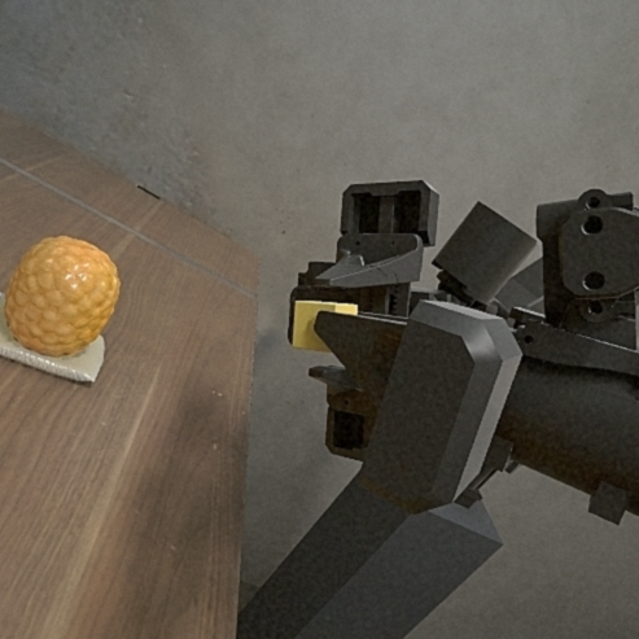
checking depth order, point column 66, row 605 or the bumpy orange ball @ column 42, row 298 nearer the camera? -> point column 66, row 605
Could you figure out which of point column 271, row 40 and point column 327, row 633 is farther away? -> point column 271, row 40
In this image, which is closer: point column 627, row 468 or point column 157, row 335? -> point column 627, row 468
